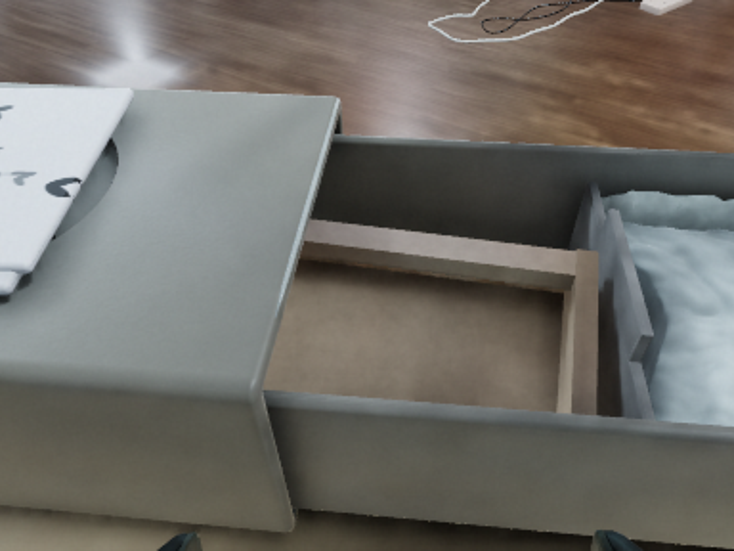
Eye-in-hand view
(1) Work out whether pixel (432,358) or pixel (457,83) is the more distant one.
Solution: Pixel (457,83)
(2) Give the depth of pixel (107,448) relative to the camera.
Solution: Approx. 5.6 in
(3) Checking: how far is pixel (469,452) from my camera right now?
Solution: Approx. 5.4 in
(4) Using depth, how far is pixel (457,83) from pixel (150,245)?
Solution: Approx. 73.9 in
